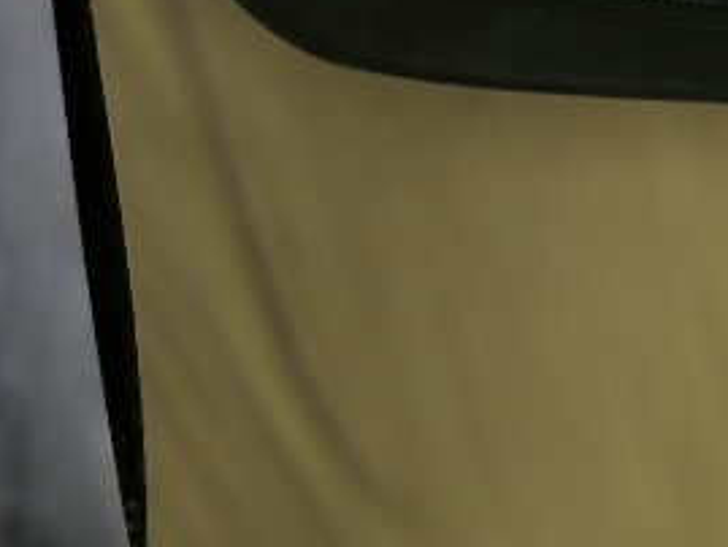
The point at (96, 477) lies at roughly 3 inches from the camera.
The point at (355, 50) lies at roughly 6 inches from the camera.
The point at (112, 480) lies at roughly 3 inches from the camera.
